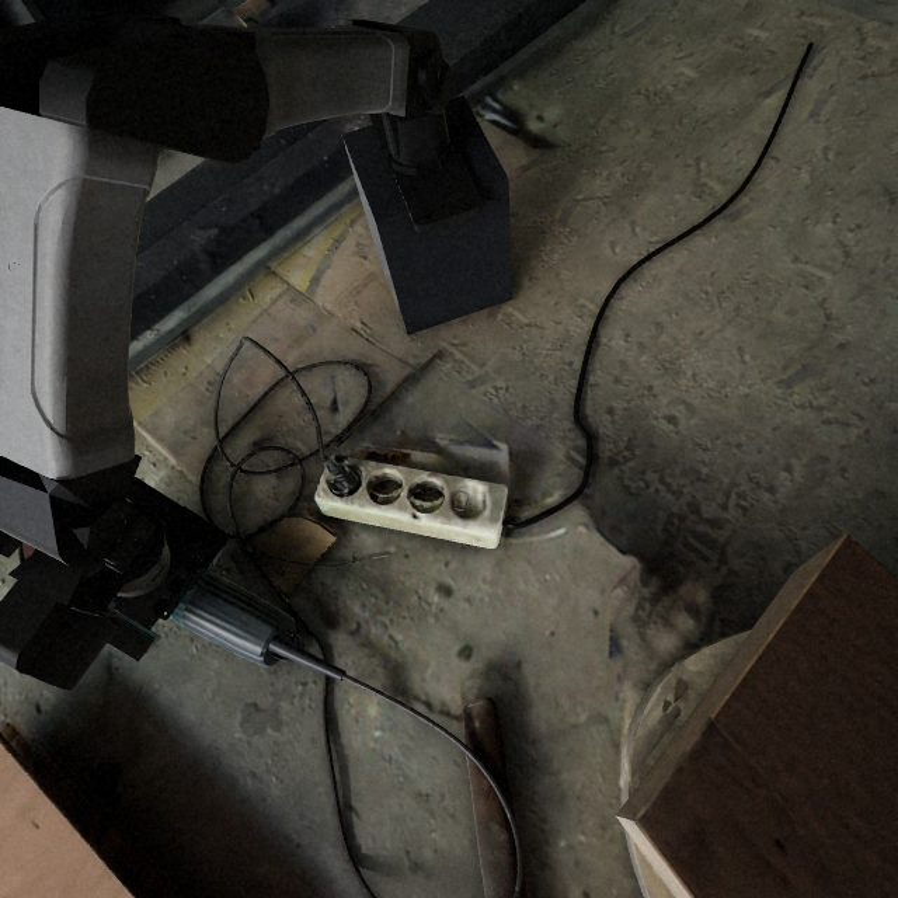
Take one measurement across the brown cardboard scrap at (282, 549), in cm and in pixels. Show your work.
True size ≈ 6.9 cm
Edge pixels: (265, 570), (309, 520)
Apparent size = √((309 - 265)² + (570 - 520)²) = 67 px
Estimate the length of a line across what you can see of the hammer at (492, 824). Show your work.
True size ≈ 2.9 cm
Edge pixels: (475, 827), (510, 823)
Apparent size = √((510 - 475)² + (827 - 823)²) = 35 px
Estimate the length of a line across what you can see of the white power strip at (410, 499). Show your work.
True size ≈ 20.1 cm
Edge pixels: (319, 481), (504, 518)
Apparent size = √((504 - 319)² + (518 - 481)²) = 189 px
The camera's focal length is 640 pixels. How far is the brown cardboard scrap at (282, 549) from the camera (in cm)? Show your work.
Distance = focal length · true size / apparent size = 640 · 6.9 / 67 = 65.9 cm
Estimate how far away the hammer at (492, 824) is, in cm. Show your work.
Distance = focal length · true size / apparent size = 640 · 2.9 / 35 = 53.0 cm
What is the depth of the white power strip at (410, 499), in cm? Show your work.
Distance = focal length · true size / apparent size = 640 · 20.1 / 189 = 68.1 cm
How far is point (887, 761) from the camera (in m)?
0.411
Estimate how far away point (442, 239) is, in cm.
68.4
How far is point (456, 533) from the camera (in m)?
0.656
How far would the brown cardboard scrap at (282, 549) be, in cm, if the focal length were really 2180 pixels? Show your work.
Distance = focal length · true size / apparent size = 2180 · 6.9 / 67 = 224.5 cm
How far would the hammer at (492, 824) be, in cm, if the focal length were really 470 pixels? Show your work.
Distance = focal length · true size / apparent size = 470 · 2.9 / 35 = 38.9 cm
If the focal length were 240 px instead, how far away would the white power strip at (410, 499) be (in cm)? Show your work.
Distance = focal length · true size / apparent size = 240 · 20.1 / 189 = 25.5 cm
